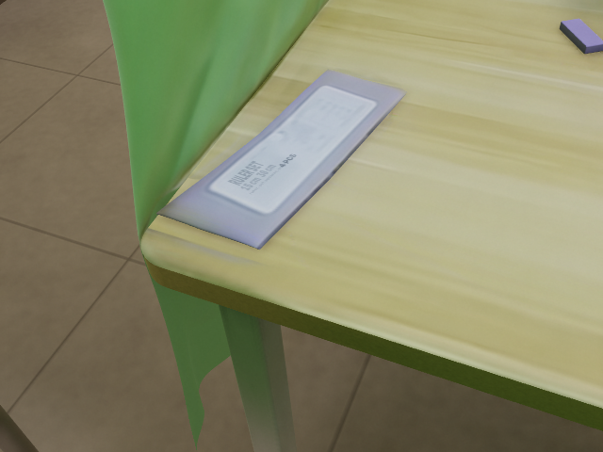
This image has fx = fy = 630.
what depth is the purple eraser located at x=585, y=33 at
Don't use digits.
sixty-three centimetres

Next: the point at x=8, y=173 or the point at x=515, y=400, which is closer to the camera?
the point at x=515, y=400

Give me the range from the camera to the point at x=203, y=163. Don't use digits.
fifty-four centimetres

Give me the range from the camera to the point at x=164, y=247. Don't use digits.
forty-eight centimetres

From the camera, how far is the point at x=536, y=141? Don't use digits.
fifty-four centimetres

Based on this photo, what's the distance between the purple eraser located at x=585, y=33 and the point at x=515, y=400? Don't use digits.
forty-one centimetres

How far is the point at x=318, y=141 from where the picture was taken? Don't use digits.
fifty-five centimetres

